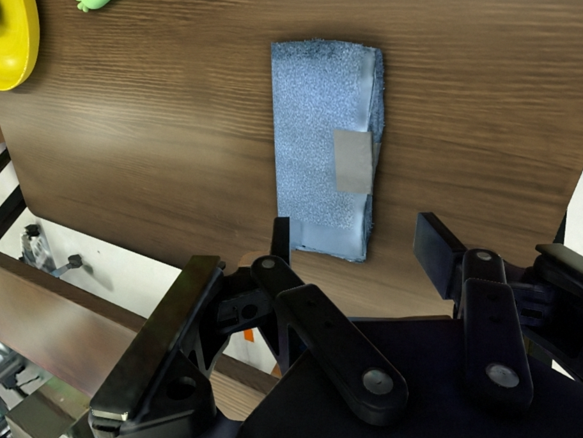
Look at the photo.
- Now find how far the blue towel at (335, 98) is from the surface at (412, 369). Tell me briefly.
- approx 0.206 m
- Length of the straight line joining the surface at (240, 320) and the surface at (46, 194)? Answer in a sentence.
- That's roughly 0.502 m.
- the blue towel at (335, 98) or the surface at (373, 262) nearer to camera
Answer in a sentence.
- The closer one is the blue towel at (335, 98).
